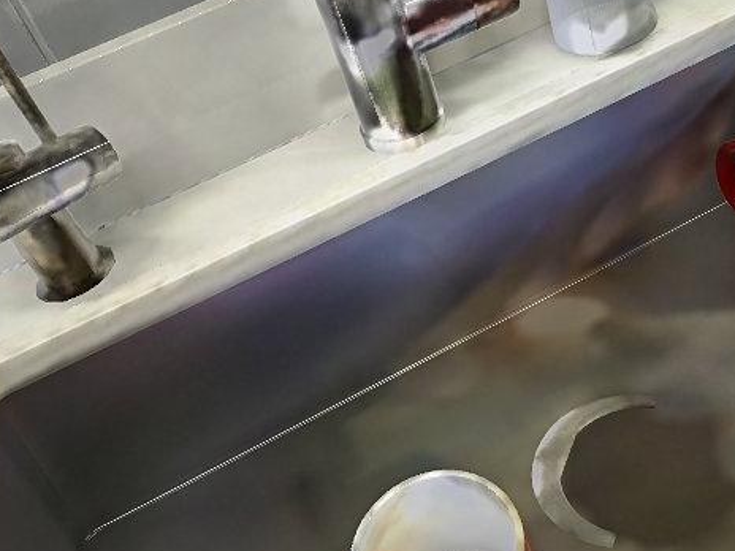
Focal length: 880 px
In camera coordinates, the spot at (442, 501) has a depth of 18.0 in.
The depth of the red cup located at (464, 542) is 18.9 in.
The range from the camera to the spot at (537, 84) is 21.4 in.
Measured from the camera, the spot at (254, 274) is 20.6 in away.
